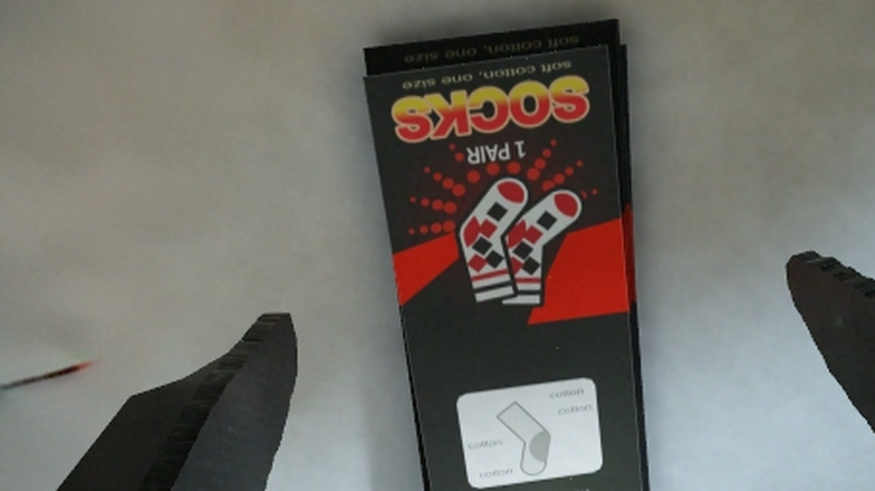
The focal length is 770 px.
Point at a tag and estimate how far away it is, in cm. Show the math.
Position in the image: (513, 163)
Edge pixels: (405, 331), (627, 302)
Apparent size = sqrt((627 - 405)^2 + (331 - 302)^2) = 224 px
True size ≈ 6.4 cm
Distance from the camera = focal length * true size / apparent size = 770 * 6.4 / 224 = 22.0 cm
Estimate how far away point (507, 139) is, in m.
0.206
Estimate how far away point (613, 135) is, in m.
0.207
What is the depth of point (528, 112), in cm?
20.5
